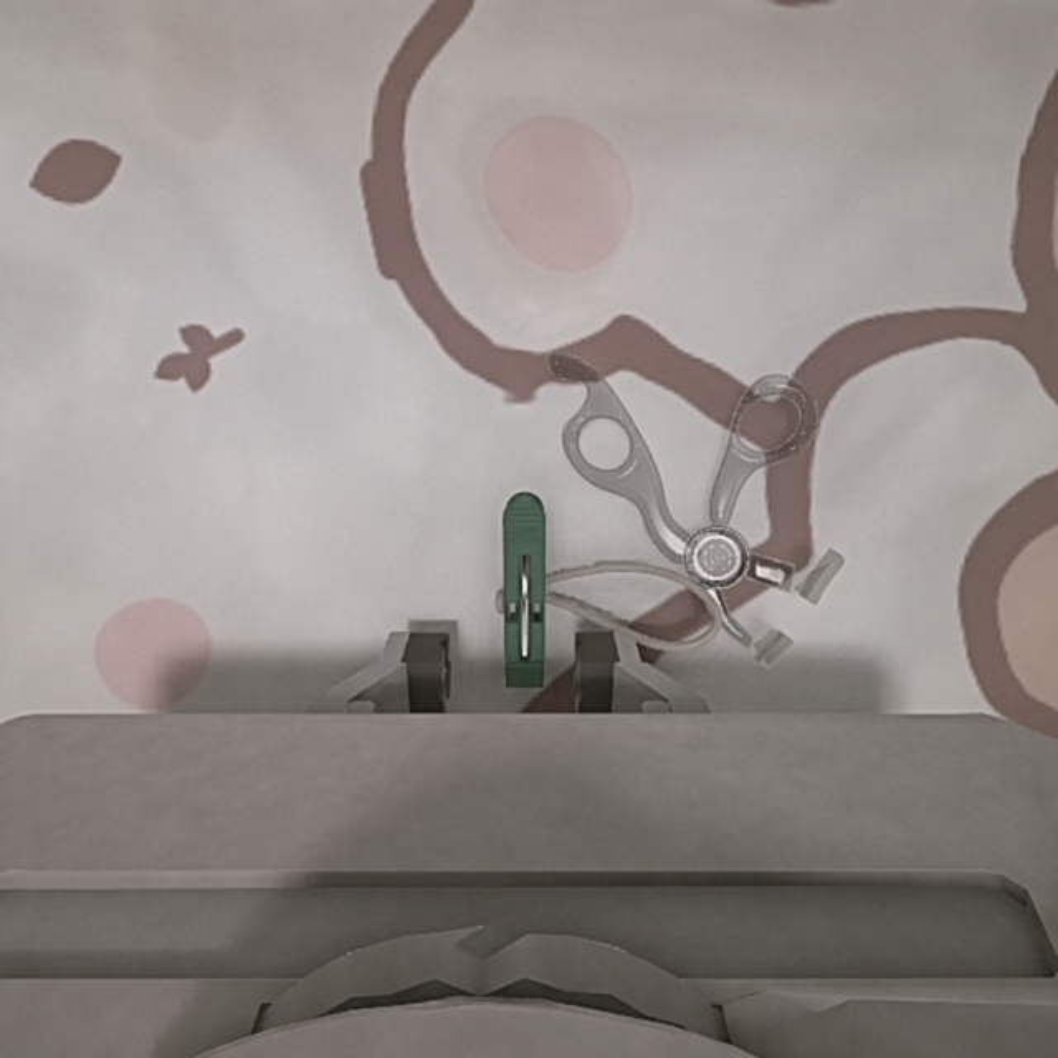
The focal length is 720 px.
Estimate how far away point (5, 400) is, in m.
0.21
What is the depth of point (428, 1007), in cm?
5.6
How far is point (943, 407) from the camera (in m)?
0.21
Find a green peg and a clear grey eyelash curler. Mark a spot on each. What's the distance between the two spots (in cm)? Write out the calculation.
Green peg: pixel (521, 514), depth ~ 17.8 cm
Clear grey eyelash curler: pixel (711, 566), depth ~ 18.8 cm
Offset in the image plane ~ 5.1 cm
Depth offset = 18.8 - 17.8 = 1.0 cm
Total distance = sqrt(offset in the image plane**2 + depth offset**2) = sqrt(5.1**2 + 1.0**2) = 5.2 cm
